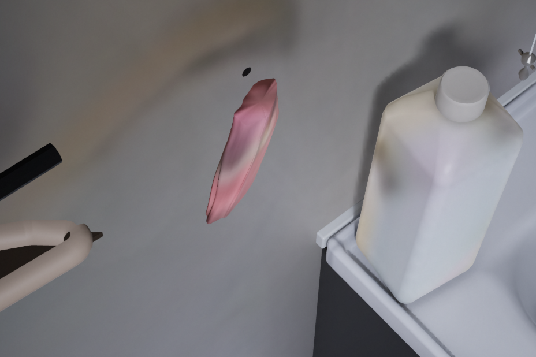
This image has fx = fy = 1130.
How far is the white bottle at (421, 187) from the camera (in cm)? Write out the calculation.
Real span: about 10.7 cm
Opposite edges: (370, 166), (492, 216)
Span in pixels = sqrt((492 - 370)^2 + (216 - 166)^2) = 132 px
Depth = focal length * real span / span in pixels = 1130 * 10.7 / 132 = 91.6 cm
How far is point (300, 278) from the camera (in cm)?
105.8
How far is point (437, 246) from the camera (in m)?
0.899
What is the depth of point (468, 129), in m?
0.807
